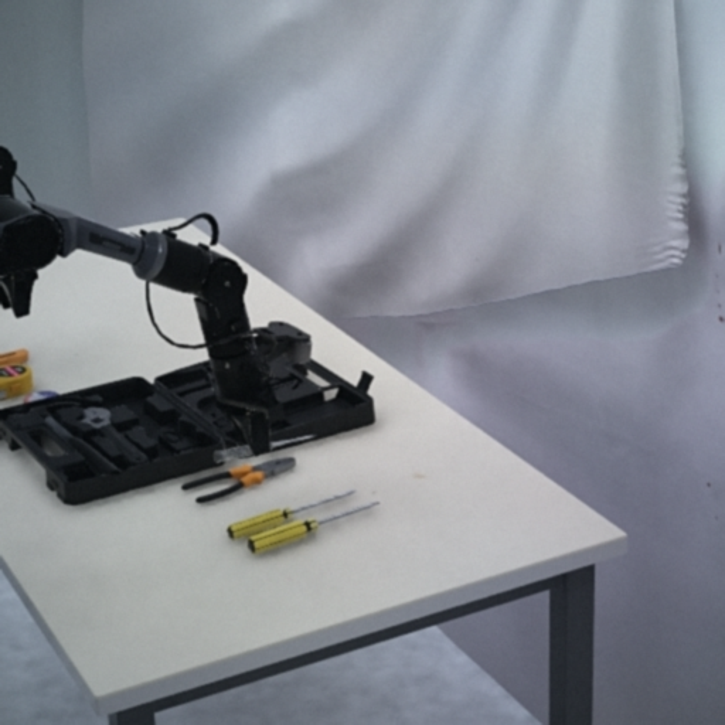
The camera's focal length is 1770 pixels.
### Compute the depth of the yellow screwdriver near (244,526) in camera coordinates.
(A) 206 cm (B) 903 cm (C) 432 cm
(A) 206 cm

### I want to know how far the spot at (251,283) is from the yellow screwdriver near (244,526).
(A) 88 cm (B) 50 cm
(A) 88 cm

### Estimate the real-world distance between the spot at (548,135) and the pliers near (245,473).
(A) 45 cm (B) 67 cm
(B) 67 cm

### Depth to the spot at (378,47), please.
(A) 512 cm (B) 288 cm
(B) 288 cm

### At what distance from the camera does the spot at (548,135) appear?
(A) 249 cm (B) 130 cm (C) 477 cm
(A) 249 cm

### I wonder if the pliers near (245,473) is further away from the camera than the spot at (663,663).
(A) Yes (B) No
(B) No

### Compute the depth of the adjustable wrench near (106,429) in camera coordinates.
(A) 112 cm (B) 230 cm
(B) 230 cm

